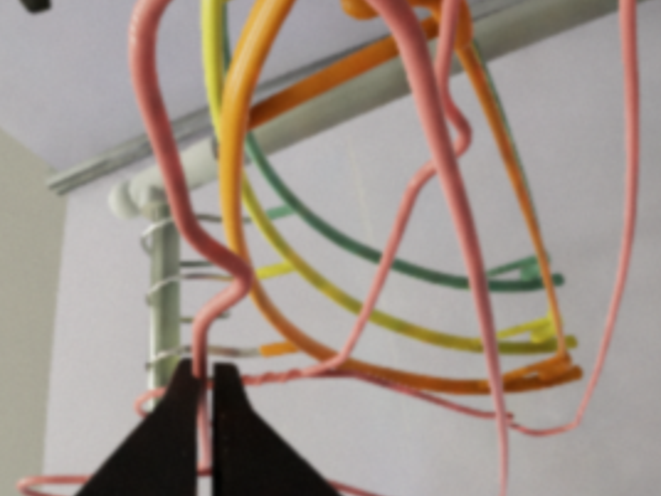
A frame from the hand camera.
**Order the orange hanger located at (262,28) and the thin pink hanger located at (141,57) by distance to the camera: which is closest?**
The thin pink hanger

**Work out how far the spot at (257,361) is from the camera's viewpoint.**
26.0 in

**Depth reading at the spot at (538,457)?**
20.2 in

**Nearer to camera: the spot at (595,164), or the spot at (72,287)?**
The spot at (595,164)

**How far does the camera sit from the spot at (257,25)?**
5.5 in

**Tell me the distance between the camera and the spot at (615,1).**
12.2 in

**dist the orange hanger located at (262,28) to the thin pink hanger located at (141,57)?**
2.5 in

